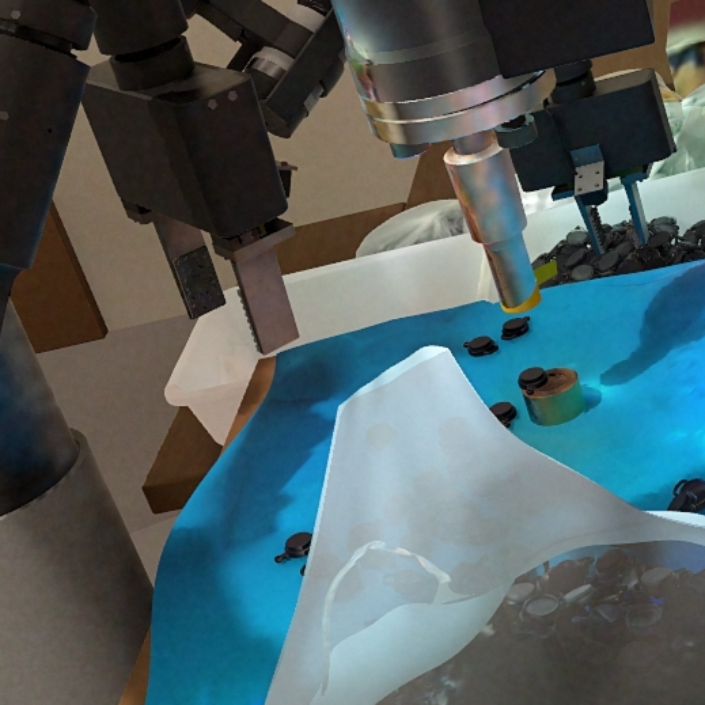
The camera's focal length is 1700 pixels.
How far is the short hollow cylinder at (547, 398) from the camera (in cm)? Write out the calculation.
Real size ~ 4.6 cm
Opposite edges: (525, 405), (581, 388)
Size in pixels = sqrt((581 - 525)**2 + (405 - 388)**2) = 59 px
Distance = focal length * real size / size in pixels = 1700 * 4.6 / 59 = 132.5 cm
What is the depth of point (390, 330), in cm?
159.9
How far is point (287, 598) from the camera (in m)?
1.23
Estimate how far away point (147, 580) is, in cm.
161.0
